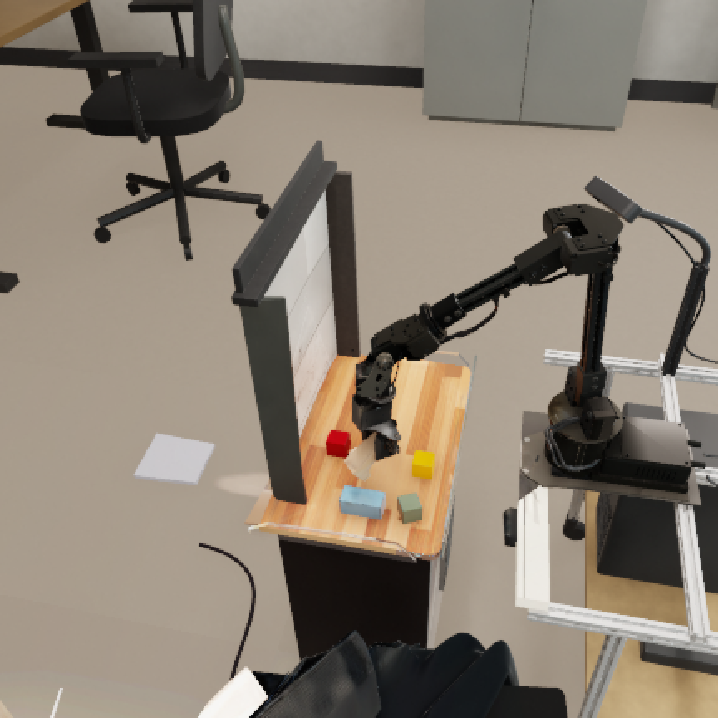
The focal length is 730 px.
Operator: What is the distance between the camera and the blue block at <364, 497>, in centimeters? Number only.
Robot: 102.4
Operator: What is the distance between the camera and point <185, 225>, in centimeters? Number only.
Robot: 257.0
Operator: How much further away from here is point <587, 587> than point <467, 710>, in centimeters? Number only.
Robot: 49.7
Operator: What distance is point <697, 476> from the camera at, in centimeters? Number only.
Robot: 109.3
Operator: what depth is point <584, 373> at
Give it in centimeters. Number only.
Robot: 95.9
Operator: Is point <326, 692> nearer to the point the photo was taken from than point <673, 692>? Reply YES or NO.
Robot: YES
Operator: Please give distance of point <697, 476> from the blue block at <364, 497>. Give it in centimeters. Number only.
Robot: 50.7
